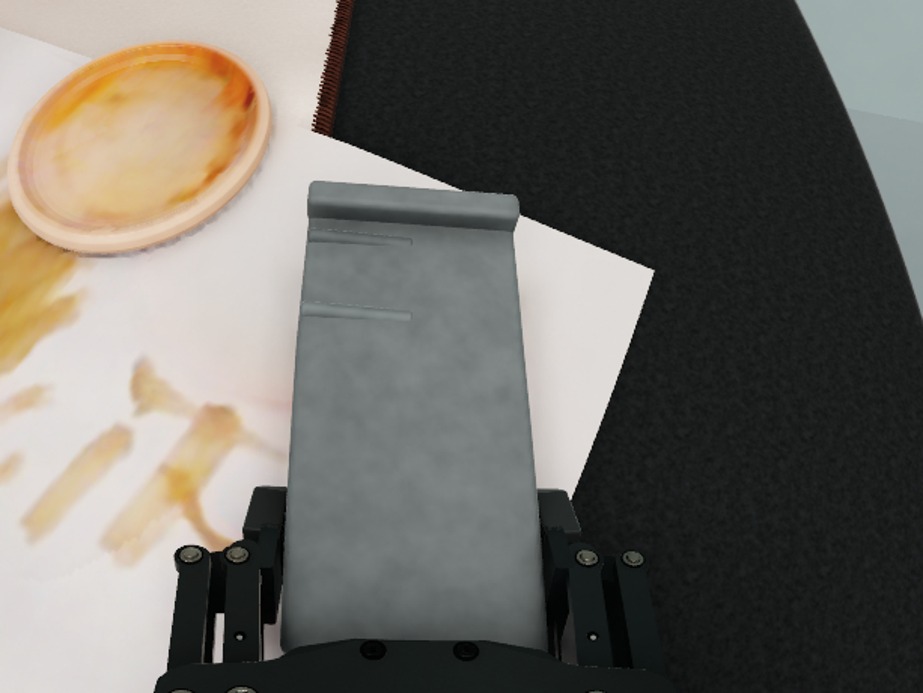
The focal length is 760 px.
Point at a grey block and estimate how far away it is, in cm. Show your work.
Position in the image: (422, 305)
Edges: (290, 418), (529, 415)
Size in the image = √((529 - 290)² + (418 - 415)²) = 239 px
True size ≈ 5.6 cm
Depth = focal length × true size / size in the image = 760 × 5.6 / 239 = 17.8 cm
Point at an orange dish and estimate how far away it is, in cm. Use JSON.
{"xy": [139, 139], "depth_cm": 27.3}
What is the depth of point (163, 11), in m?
0.328
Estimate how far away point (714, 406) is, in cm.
22.3
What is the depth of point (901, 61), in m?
0.620
